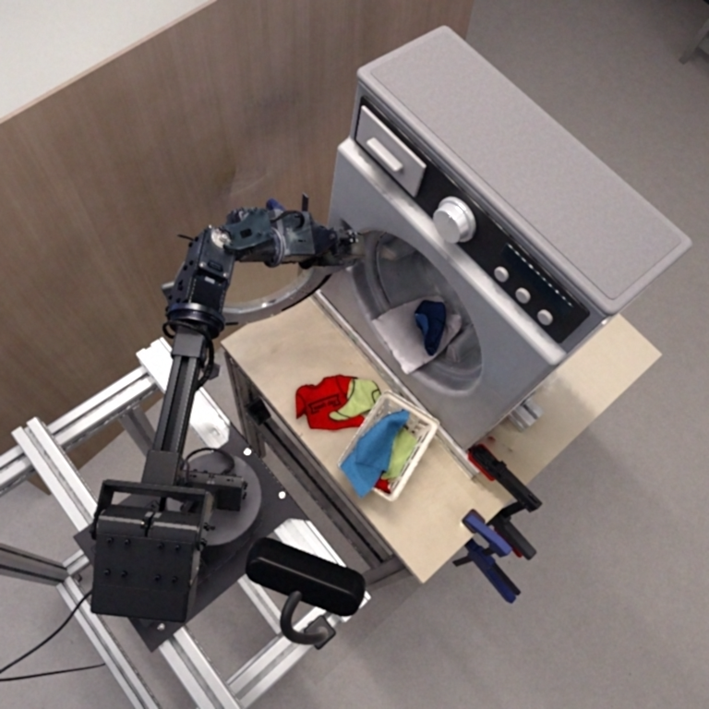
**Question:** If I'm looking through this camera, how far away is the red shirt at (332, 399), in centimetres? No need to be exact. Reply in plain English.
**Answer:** The camera is 99 cm from the red shirt at (332, 399).

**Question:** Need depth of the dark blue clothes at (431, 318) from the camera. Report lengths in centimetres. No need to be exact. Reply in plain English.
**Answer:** Close to 95 cm.

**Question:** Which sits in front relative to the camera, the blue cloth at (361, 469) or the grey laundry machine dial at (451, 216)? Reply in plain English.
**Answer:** That would be the grey laundry machine dial.

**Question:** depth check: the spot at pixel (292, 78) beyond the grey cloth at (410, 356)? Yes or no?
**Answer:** Yes

